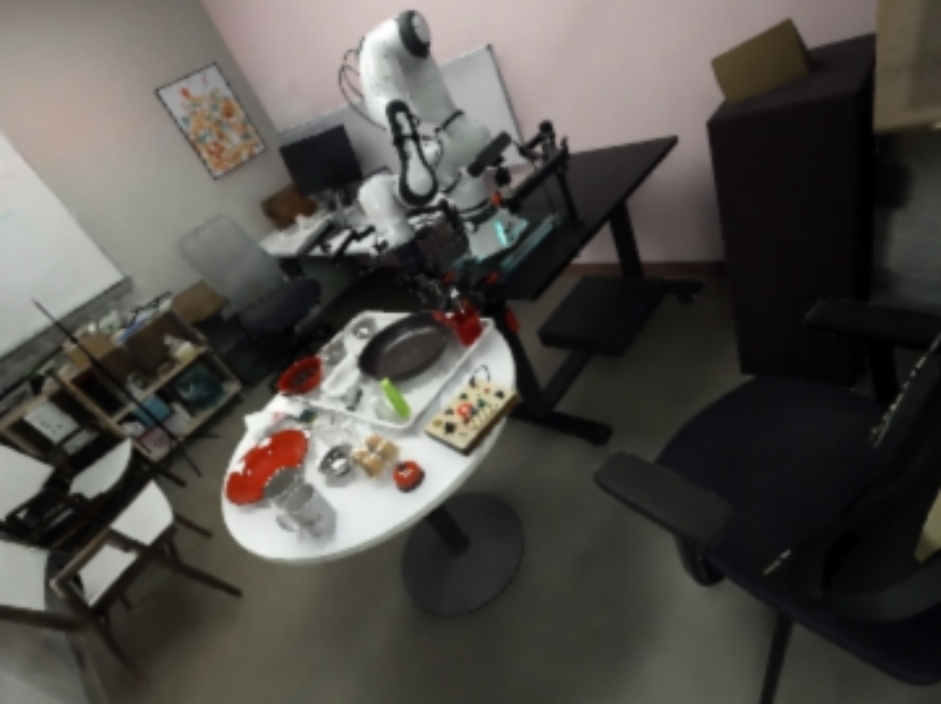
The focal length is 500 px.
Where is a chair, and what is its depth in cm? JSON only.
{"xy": [295, 293], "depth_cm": 316.0}
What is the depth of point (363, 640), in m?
1.706
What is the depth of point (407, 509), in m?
1.077
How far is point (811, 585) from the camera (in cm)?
70.4
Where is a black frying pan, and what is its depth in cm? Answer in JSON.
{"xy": [428, 340], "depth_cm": 157.6}
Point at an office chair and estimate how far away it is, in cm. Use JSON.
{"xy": [939, 569], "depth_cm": 51.5}
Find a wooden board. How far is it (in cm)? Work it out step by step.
Pixel: (460, 428)
Opposite edges: (443, 444), (501, 386)
Size in pixels = √((501 - 443)² + (444 - 386)²) = 82 px
Actual size ≈ 20.0 cm
Distance from the camera = focal length × actual size / size in pixels = 500 × 20.0 / 82 = 122.0 cm
